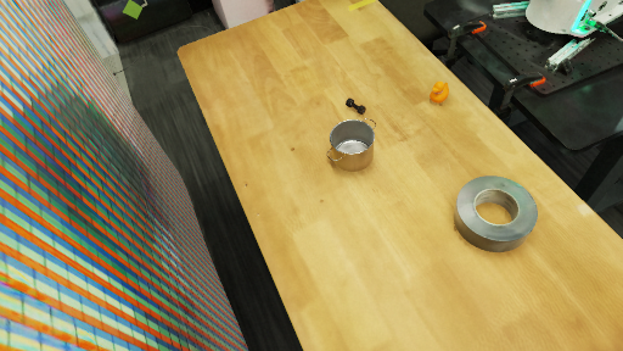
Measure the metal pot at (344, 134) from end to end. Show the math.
Real span ≈ 11.4 cm
Edges: (348, 171), (352, 119)
Apparent span = √((352 − 348)² + (171 − 119)²) = 52 px
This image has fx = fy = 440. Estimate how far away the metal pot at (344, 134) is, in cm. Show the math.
Distance from the camera = focal length × real span / apparent span = 440 × 11.4 / 52 = 96.5 cm
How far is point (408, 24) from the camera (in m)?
1.638
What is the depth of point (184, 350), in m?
0.868
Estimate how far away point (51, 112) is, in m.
0.787
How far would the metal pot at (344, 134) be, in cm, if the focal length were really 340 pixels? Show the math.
Distance from the camera = focal length × real span / apparent span = 340 × 11.4 / 52 = 74.5 cm
